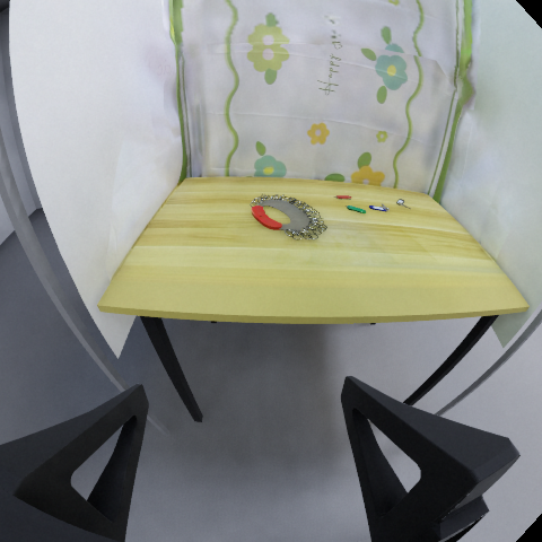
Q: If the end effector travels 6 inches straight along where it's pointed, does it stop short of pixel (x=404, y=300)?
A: yes
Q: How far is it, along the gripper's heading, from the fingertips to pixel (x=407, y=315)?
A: roughly 10.7 inches
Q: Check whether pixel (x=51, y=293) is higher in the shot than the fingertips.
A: yes
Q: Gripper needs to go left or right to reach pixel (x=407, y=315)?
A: right
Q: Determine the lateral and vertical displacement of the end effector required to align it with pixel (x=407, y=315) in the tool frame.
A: 11.3 inches to the right, 4.6 inches down
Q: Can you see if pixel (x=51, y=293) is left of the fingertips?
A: yes
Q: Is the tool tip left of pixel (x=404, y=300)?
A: yes
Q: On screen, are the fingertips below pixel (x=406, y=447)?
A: no
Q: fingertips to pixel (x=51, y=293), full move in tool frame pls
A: 12.7 inches to the left, 2.3 inches down, 9.5 inches forward
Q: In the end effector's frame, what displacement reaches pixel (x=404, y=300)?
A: 11.8 inches to the right, 4.1 inches down, 12.0 inches forward
